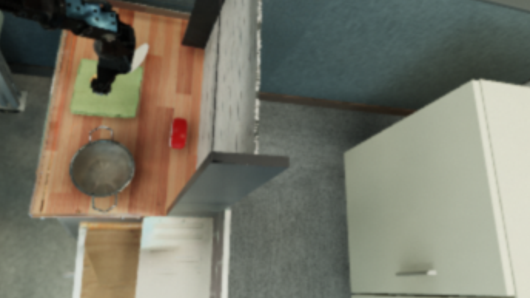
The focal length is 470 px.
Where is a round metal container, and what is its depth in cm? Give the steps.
Position in the image: (99, 165)
Edges: (83, 146), (121, 191)
Size in the image = sqrt((121 - 83)^2 + (191 - 146)^2) = 59 px
Actual size: about 9.9 cm
Depth = focal length * actual size / size in the image = 470 * 9.9 / 59 = 78.9 cm
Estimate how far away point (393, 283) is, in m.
1.21
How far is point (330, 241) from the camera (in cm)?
149.2
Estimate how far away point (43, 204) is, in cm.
74.4
